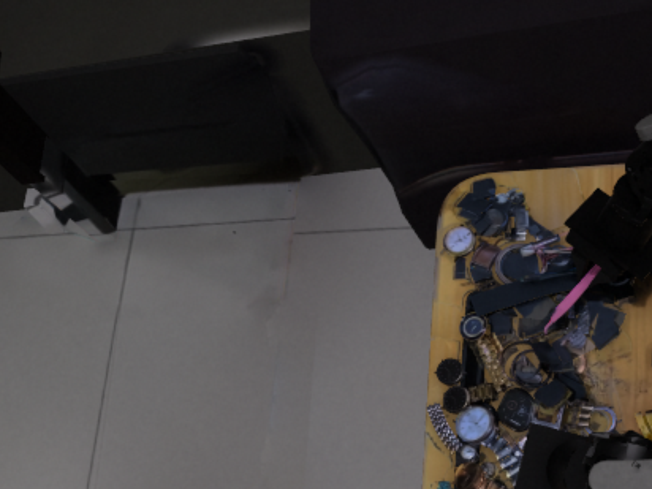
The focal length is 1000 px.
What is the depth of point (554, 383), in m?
1.206
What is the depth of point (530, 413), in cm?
120.9
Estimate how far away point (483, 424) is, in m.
1.204
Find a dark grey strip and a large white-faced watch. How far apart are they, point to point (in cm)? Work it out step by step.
Dark grey strip: pixel (500, 298), depth ≈ 125.3 cm
Large white-faced watch: pixel (473, 431), depth ≈ 120.6 cm
Difference in the image plane ≈ 16.7 cm
Depth difference = 125.3 − 120.6 = 4.7 cm
Total distance = √(difference in the image plane² + depth difference²) = √(16.7² + 4.7²) = 17.3 cm
